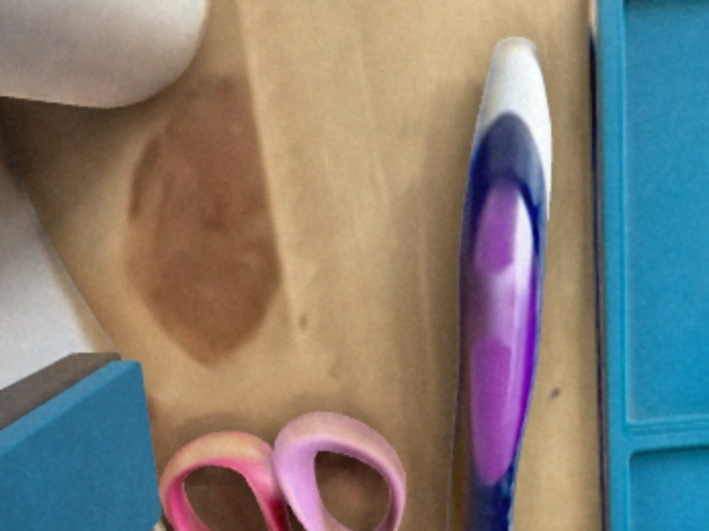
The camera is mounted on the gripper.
The z-distance from the camera to the purple toothbrush near x=488, y=417 is 13.4 cm.
The z-distance from the camera to the surface at x=533, y=179 is 12.6 cm.
The z-distance from the camera to the surface at x=605, y=400 is 14.0 cm.
The z-distance from the camera to the surface at x=593, y=121 is 13.2 cm.
